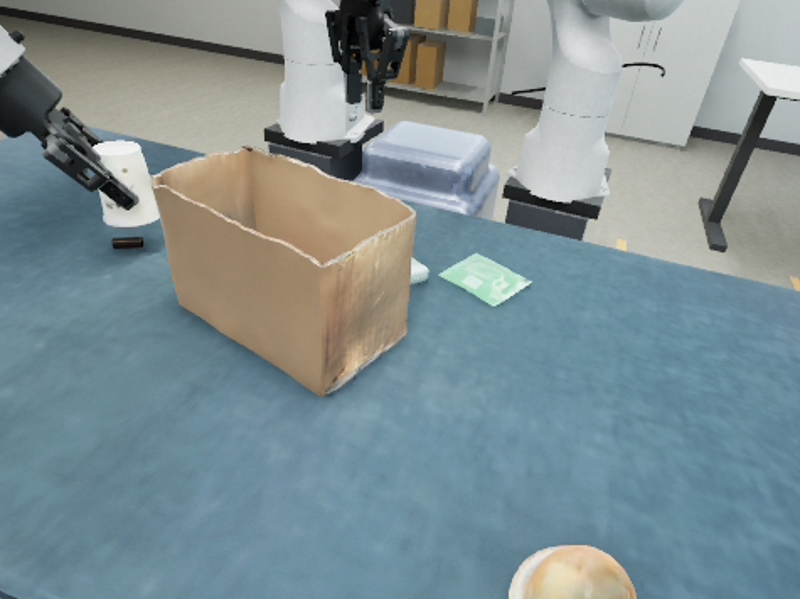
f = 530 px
Edge to edge, the cardboard box located at (304,234) spans about 8.0 inches.
From one end to the other, the cardboard box located at (304,234) is roughly 11.7 inches.
